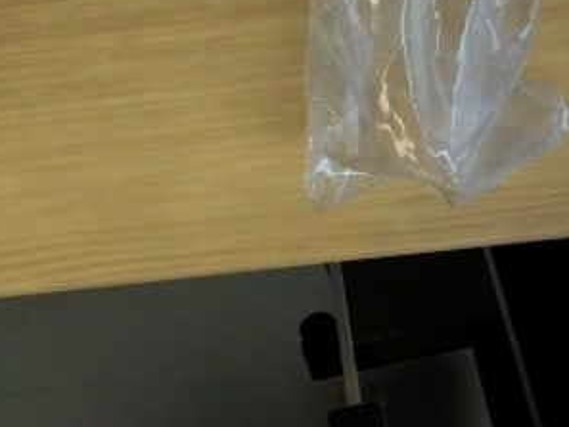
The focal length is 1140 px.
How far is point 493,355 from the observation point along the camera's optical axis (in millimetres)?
1742

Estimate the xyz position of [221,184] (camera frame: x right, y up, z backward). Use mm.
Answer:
(-25, 11, -444)

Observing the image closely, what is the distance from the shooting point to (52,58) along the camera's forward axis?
40.1cm

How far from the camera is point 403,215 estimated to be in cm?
46.0

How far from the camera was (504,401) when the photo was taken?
167.5 centimetres

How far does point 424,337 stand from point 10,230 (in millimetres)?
1412

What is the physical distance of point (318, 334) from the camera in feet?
6.224

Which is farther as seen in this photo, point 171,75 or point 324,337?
point 324,337

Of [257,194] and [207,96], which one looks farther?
[257,194]

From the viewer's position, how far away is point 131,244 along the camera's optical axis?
1.514 ft

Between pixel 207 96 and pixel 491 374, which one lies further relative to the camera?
pixel 491 374

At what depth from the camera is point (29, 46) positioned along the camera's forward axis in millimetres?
397

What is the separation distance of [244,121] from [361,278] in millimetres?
1178

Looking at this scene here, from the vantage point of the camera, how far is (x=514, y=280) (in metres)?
0.600

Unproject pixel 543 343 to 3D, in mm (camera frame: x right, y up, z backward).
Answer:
(127, -64, -566)

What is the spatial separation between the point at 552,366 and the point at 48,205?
0.258 meters
